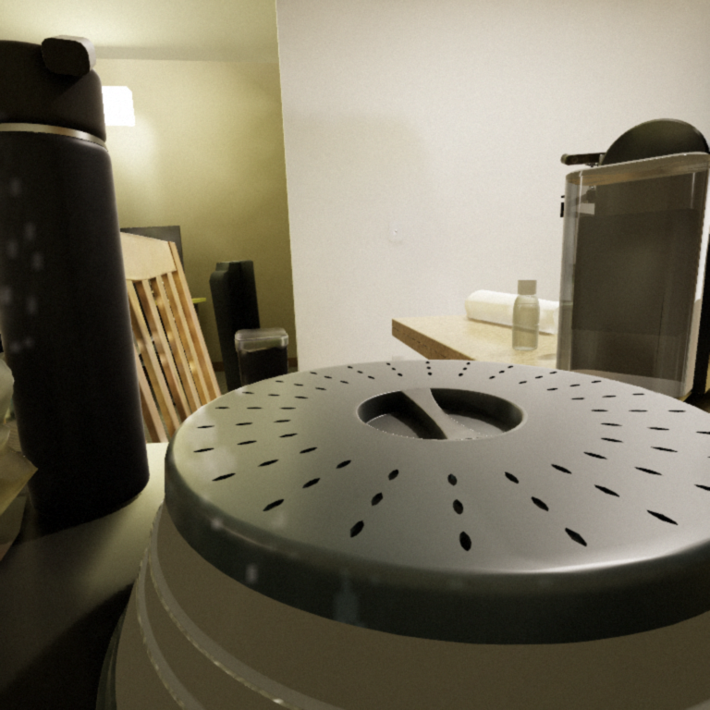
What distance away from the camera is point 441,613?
8.9 centimetres

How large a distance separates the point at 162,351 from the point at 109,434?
522 mm

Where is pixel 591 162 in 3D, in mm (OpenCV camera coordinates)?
(697, -569, 1354)

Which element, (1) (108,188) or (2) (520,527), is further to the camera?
(1) (108,188)

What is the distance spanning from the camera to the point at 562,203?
163.5cm

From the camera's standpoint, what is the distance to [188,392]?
840mm

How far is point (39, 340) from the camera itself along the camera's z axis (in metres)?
0.248

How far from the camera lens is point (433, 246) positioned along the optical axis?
2405 millimetres

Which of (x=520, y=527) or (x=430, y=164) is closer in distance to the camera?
(x=520, y=527)

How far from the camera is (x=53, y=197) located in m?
0.239

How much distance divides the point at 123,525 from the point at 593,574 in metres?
0.258

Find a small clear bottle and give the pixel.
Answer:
(528, 328)

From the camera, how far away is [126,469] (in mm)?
282

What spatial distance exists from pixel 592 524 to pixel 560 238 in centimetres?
269.8

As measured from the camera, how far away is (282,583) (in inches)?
3.95

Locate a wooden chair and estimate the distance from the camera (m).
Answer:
(140, 257), 0.741 m

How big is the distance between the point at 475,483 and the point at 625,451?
55 millimetres

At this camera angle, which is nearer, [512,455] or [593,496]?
[593,496]

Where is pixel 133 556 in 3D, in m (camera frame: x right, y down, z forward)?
(-0.114, 0.104, 0.236)
